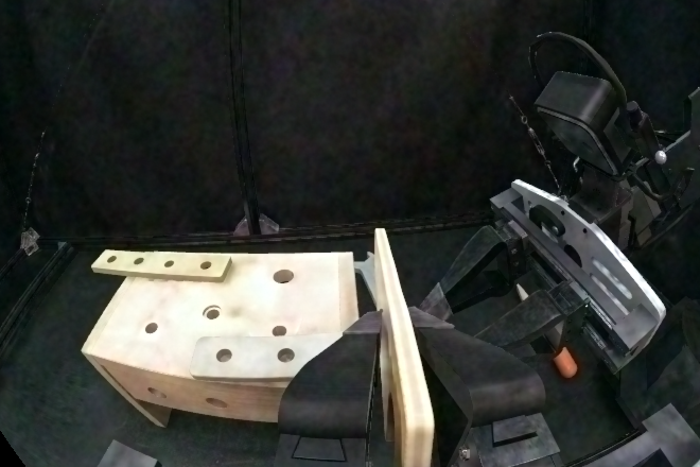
The gripper must shift which way to line up with the pale yellow strip at pixel [146, 263], left or right? Answer: left
Report the distance the pale yellow strip at pixel [146, 263] lies ahead of the fingertips along the gripper's heading. Use cm. Answer: 7.0
